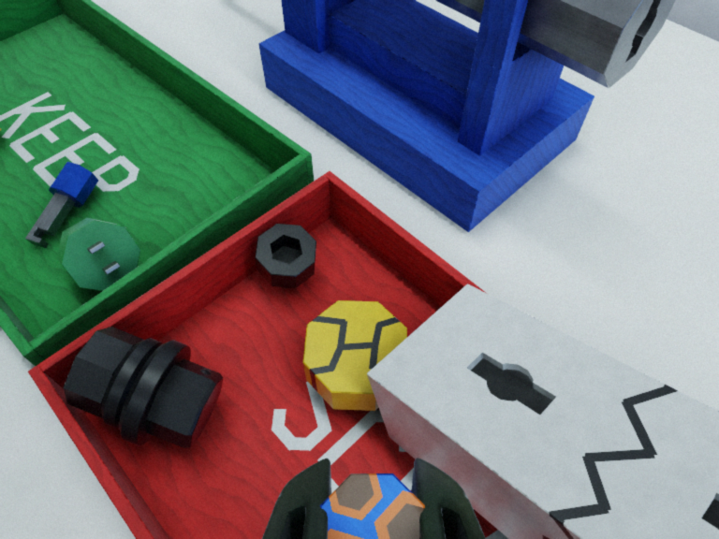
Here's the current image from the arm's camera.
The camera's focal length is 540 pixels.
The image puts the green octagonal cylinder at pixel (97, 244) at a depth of 21.3 centimetres.
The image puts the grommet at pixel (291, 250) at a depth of 24.0 centimetres.
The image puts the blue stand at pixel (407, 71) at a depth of 27.0 centimetres.
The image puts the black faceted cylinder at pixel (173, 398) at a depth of 18.3 centimetres.
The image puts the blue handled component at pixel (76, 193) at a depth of 26.1 centimetres.
